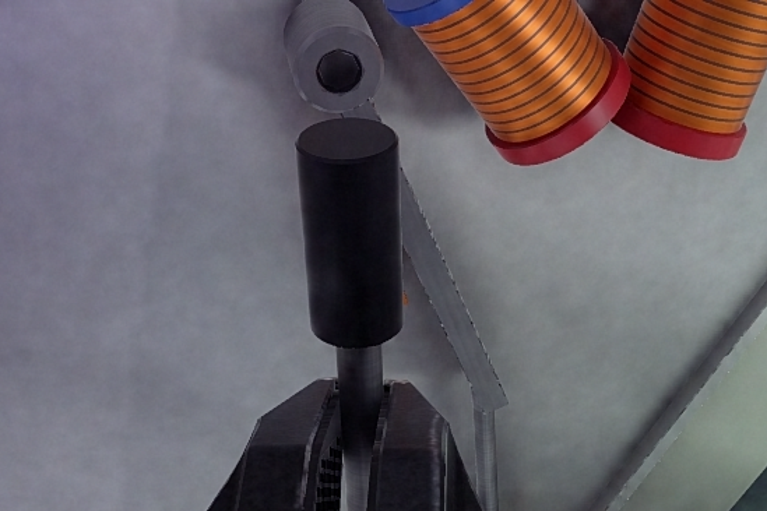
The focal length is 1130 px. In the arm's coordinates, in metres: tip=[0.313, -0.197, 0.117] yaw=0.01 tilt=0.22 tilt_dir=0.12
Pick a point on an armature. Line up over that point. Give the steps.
Armature: at (418, 238)
Spot straight below the gripper: (299, 152)
Error right in the picture ≈ 0.021 m
Error up in the picture ≈ -0.012 m
Picture right, in the arm's axes = (cos(yaw), sin(yaw)) = (cos(0.01), sin(0.01)) = (1.000, 0.010)
Picture up, in the arm's axes = (-sin(yaw), cos(yaw)) = (-0.010, 1.000)
Move = error right · picture right + error up · picture up = 0.021 · (1.000, 0.010) + (-0.012) · (-0.010, 1.000) = (0.021, -0.012) m
Goal = tip + move = (0.313, -0.197) + (0.021, -0.012) = (0.334, -0.209) m
Length of the move = √(0.021² + (-0.012)²) = 0.024 m
Lined up to begin with (within 0.02 m)? 0.024 ≥ 0.02, so no
